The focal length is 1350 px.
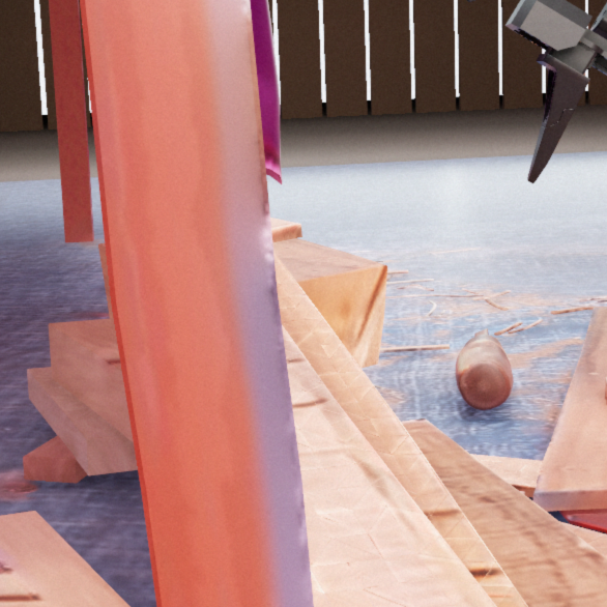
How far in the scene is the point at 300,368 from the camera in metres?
0.534

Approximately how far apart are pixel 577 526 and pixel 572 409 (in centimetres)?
18.3

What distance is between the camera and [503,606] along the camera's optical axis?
42.3 cm

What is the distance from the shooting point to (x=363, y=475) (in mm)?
467

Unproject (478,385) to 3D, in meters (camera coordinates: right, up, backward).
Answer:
(0.102, -0.048, -0.794)

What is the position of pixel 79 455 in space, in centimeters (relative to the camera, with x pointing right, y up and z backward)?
(-11.6, -7.8, -69.7)

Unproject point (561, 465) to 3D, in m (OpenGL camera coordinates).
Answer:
(0.126, -0.079, -0.663)

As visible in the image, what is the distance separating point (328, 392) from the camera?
0.519 metres

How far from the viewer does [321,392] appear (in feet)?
1.700

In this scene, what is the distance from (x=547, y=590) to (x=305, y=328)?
0.169 meters

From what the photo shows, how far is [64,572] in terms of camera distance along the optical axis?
0.549m

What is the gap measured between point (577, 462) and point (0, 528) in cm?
27.9

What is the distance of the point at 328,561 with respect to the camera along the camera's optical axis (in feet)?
1.381

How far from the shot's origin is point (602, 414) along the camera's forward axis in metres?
0.756

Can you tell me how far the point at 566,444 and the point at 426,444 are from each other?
145mm

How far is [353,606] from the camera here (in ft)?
1.319
